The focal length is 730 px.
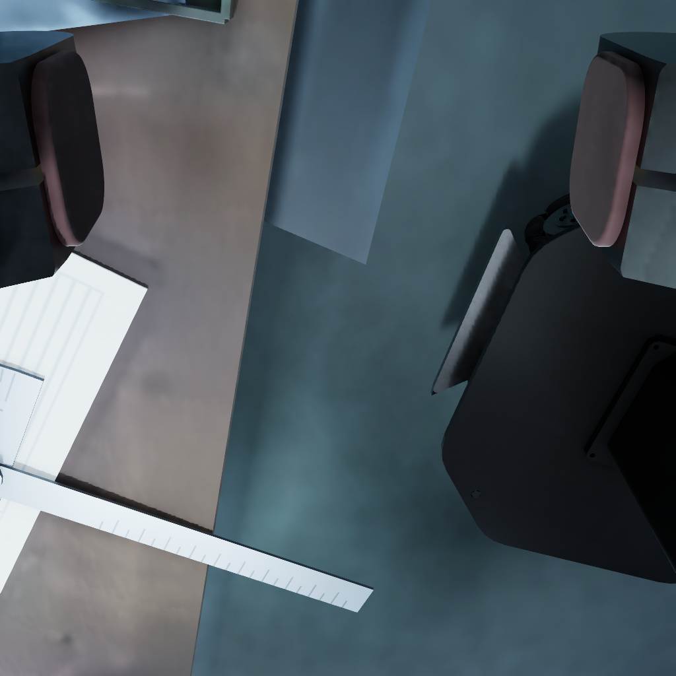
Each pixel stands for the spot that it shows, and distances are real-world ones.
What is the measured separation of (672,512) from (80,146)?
2.492ft

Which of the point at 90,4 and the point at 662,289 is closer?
the point at 90,4

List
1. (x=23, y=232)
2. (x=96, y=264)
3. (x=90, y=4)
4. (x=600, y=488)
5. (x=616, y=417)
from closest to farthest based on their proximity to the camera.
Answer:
(x=23, y=232) < (x=90, y=4) < (x=96, y=264) < (x=616, y=417) < (x=600, y=488)

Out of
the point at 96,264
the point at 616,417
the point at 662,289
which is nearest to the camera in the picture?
the point at 96,264

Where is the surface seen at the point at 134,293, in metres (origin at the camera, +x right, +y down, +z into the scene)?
(-0.063, -0.014, 0.226)

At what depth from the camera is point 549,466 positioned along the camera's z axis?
930 mm

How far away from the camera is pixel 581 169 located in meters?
0.14

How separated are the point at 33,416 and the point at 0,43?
0.500 ft

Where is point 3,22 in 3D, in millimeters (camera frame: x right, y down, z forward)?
(-84, -79, 184)

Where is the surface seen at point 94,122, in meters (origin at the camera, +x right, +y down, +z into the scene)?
(-0.046, -0.041, 0.138)

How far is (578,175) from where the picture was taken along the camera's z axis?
138 mm

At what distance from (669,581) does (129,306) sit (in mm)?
1022

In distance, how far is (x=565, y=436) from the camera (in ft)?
2.98

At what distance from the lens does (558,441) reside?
0.91 m

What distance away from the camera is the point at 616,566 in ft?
3.32

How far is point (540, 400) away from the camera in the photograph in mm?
883

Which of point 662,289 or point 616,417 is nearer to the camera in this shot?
point 662,289

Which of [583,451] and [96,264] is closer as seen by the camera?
[96,264]

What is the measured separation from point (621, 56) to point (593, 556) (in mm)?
996

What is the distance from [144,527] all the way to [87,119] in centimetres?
17.6

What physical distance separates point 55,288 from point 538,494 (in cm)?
83.5

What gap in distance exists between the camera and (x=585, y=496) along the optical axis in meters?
0.95

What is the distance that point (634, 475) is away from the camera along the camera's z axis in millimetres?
826
